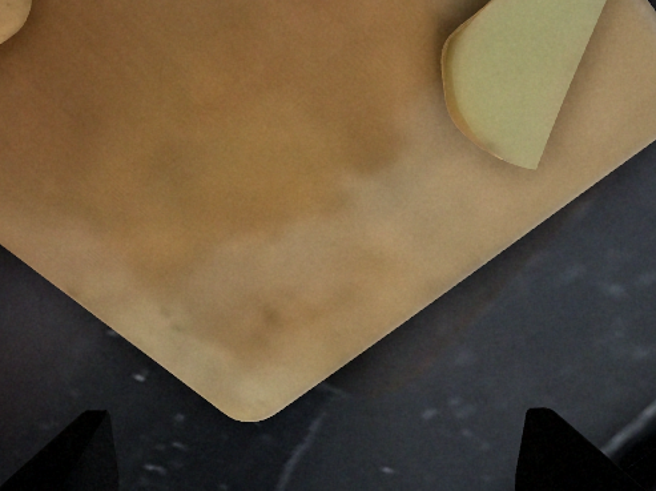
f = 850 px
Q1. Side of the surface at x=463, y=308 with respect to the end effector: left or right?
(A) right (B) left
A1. (A)

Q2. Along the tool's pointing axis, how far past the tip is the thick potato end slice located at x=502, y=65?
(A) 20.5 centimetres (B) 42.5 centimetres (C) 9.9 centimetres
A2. (C)

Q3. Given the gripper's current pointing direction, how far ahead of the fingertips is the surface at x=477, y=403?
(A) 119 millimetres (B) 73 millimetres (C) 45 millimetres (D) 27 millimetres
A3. (A)

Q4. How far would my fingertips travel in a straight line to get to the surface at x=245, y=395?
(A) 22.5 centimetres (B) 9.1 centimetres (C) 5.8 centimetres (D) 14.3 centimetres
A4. (D)

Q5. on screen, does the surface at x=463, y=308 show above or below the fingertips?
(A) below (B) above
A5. (B)

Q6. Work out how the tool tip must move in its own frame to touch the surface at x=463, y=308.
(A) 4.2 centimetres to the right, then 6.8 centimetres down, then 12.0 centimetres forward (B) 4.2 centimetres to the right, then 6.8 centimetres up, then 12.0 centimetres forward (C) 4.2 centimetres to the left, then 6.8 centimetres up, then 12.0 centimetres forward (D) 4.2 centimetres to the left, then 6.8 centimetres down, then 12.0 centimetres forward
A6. (A)

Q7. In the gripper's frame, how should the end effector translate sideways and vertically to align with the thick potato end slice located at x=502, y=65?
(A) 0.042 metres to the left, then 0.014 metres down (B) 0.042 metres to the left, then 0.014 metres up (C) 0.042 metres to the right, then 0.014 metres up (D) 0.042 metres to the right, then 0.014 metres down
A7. (C)

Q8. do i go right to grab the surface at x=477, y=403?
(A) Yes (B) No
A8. (A)

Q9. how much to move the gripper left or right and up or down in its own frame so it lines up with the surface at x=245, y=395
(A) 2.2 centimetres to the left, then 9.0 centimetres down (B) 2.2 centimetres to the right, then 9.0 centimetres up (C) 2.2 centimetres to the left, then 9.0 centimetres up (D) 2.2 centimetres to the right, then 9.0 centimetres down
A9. (A)

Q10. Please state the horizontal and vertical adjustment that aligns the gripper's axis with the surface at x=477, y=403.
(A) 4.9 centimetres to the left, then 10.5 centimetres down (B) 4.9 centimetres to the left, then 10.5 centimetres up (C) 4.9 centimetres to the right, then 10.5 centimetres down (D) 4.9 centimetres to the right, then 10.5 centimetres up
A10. (C)

